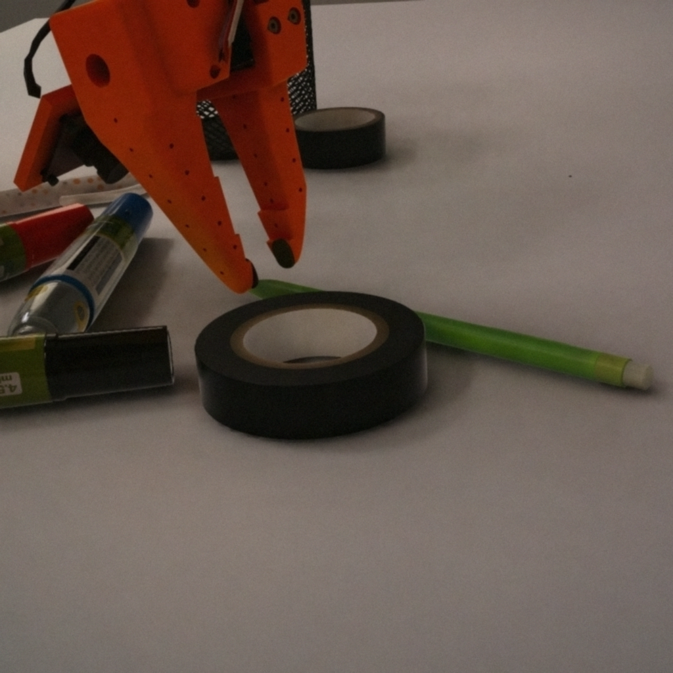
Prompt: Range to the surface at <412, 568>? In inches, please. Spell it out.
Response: Ten inches

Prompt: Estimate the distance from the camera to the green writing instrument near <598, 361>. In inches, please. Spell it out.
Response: Twelve inches

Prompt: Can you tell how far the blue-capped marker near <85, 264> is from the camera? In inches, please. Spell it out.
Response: Fifteen inches

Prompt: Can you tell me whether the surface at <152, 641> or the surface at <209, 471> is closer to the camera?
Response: The surface at <152, 641>

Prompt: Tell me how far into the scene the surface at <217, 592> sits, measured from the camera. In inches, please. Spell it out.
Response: Ten inches

